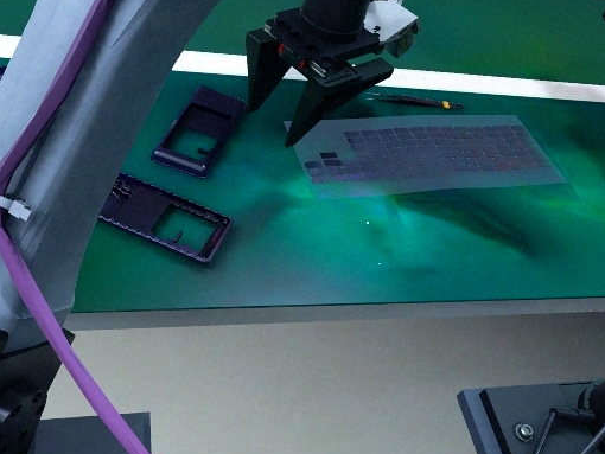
From where this photo was taken, how far away is the black tweezers @ (432,103), in centimetres? 72.8 centimeters.
Tell me the distance from the viewpoint to the black plastic housing @ (207,114). Measure in centimetres. 62.2 centimeters.
When you look at this photo, can you tell me which of the two, the spot at (349,83) or the white strip @ (492,83), is positioned farther away from the camera that took it? The white strip @ (492,83).
As seen in the photo, which lies farther from the camera: the spot at (176,126) or the spot at (513,404)? The spot at (176,126).
depth check: the spot at (107,402) vs the spot at (488,404), which is farther The spot at (488,404).
Let me know the depth of the spot at (56,280). Measure in centimetres. 26.5 centimeters.
